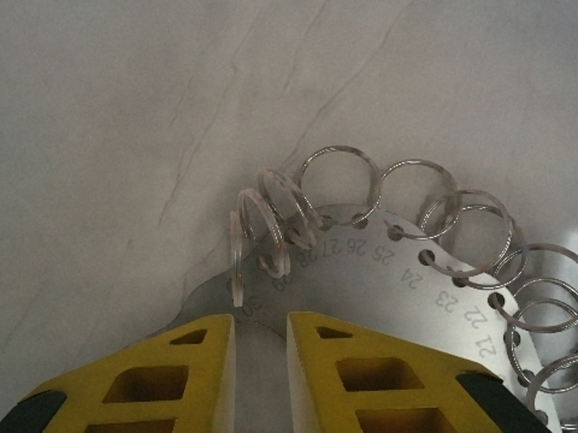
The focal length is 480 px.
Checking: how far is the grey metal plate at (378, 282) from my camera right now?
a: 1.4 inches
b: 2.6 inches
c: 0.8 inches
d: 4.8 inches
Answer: d
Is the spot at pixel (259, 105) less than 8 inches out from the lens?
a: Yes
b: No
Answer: a
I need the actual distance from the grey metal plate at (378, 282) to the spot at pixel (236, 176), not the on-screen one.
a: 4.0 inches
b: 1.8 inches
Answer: b
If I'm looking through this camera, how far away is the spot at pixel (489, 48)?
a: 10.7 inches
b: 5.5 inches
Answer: b
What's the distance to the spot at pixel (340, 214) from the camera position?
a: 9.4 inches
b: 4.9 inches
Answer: b
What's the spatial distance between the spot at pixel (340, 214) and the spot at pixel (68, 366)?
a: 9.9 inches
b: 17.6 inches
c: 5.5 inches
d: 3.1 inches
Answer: d
